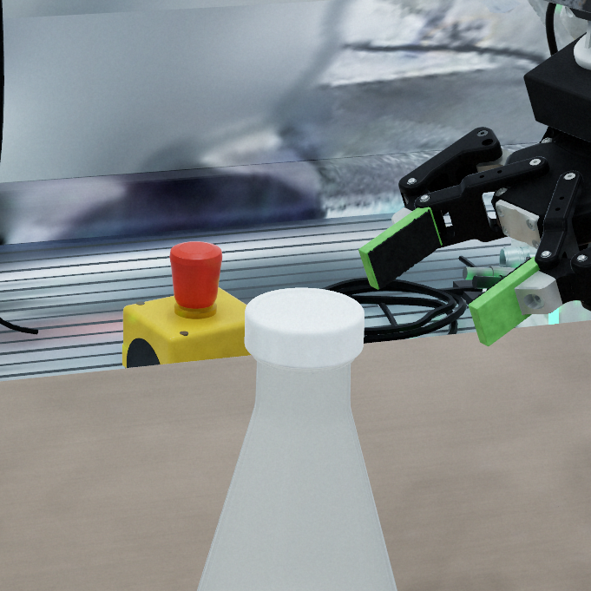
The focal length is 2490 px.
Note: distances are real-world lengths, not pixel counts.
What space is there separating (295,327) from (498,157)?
189mm

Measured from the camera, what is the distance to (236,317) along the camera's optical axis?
68.64 inches

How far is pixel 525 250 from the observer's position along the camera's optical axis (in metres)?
1.858

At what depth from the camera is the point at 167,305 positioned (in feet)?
5.779

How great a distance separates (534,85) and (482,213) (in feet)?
0.224

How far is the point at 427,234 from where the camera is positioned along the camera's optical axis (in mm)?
1222

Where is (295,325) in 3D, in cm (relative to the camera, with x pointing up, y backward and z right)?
(-1.4, -111.6, 0.0)

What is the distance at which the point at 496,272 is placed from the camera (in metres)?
1.829

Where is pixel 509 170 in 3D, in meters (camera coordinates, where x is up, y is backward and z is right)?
(0.061, -1.216, 0.105)

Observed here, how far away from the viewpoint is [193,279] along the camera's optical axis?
1.725m

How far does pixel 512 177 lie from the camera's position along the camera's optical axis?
1213 mm

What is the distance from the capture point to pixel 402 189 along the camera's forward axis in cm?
124.0
